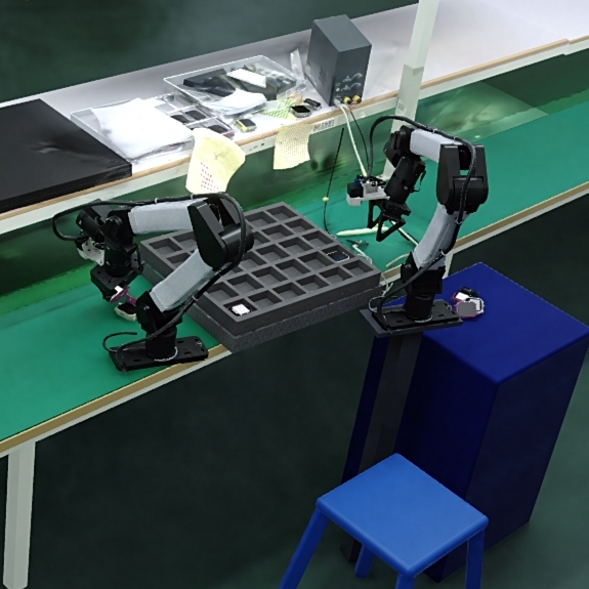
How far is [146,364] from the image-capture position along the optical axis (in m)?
2.615

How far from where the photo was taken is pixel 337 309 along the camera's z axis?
113.72 inches

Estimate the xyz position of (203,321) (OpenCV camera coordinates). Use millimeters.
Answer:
(-195, 57, 2764)

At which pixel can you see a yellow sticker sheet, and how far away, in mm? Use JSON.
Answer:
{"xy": [286, 145], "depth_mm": 3140}

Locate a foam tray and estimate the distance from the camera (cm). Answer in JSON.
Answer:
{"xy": [274, 288], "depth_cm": 281.2}

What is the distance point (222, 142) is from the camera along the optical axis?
9.705 feet

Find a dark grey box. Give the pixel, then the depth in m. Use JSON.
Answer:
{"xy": [340, 69], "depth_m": 3.191}

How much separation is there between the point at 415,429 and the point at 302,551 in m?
0.476

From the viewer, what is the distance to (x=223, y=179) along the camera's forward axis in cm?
301.3

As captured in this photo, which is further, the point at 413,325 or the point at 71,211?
the point at 413,325

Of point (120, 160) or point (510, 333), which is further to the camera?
point (510, 333)

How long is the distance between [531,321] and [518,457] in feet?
1.155

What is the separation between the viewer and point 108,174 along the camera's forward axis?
2720 mm

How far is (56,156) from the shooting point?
2.732 m

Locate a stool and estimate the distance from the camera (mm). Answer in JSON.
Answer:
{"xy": [392, 513], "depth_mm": 2816}

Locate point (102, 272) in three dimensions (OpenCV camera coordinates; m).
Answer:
(-0.397, -0.045, 2.669)

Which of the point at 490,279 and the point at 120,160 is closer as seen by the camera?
the point at 120,160

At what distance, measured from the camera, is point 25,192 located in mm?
2586

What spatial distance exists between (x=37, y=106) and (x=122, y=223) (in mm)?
541

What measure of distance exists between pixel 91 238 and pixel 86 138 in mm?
306

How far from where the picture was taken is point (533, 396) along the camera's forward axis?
313.1cm
